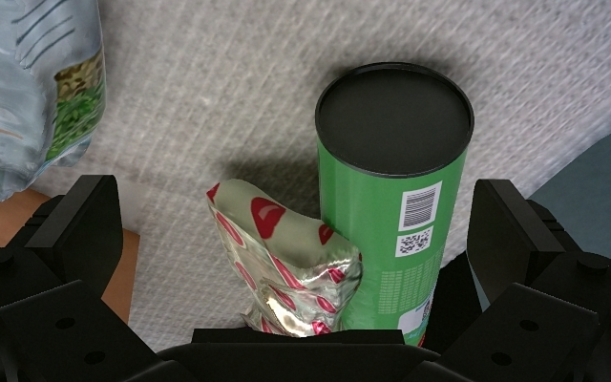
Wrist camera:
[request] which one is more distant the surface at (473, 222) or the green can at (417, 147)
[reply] green can at (417, 147)
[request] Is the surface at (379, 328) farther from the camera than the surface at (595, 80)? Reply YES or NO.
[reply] YES
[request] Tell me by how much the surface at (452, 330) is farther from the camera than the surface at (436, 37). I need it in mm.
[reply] 436
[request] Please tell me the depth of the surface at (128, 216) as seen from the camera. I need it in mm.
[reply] 372
